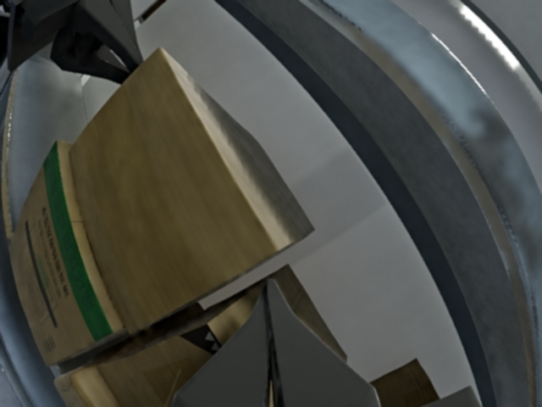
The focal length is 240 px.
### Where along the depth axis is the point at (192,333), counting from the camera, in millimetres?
104

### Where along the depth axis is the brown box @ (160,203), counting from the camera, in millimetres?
101

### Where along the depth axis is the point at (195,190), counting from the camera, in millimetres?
97

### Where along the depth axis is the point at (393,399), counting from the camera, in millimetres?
195

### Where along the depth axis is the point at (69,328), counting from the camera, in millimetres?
110

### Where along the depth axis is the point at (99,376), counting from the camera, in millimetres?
124

